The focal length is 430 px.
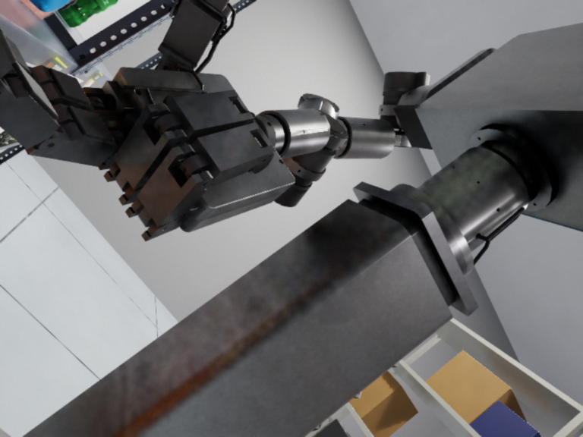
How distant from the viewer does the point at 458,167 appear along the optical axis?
50.9cm

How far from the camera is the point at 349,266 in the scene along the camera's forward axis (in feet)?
1.395

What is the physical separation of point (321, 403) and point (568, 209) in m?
0.363

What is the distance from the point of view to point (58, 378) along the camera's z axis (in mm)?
1712

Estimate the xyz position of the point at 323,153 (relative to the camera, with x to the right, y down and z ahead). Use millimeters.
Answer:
(39, -80, 529)

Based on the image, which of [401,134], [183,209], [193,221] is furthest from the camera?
[401,134]

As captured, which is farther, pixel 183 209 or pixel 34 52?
pixel 34 52

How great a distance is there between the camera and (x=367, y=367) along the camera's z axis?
45.5 cm

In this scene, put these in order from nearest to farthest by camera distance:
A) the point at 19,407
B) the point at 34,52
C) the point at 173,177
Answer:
the point at 173,177
the point at 34,52
the point at 19,407

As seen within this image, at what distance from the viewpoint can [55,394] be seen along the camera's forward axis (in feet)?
5.329

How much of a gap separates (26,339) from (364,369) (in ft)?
5.573

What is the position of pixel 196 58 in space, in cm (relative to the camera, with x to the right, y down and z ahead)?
(-8.1, -13.6, 36.7)

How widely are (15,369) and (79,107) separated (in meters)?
1.619

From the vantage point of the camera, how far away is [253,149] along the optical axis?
0.917ft

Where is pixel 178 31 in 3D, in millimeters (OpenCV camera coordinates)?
(-92, -153, 352)

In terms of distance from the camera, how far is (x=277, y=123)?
41.5 centimetres

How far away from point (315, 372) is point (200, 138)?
0.282 meters

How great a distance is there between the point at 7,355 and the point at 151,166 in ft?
5.406

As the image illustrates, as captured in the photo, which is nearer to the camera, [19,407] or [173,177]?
[173,177]

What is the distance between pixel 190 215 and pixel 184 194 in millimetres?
52

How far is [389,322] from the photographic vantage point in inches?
17.70

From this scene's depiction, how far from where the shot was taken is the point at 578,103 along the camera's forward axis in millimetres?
422

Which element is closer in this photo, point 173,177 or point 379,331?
point 173,177
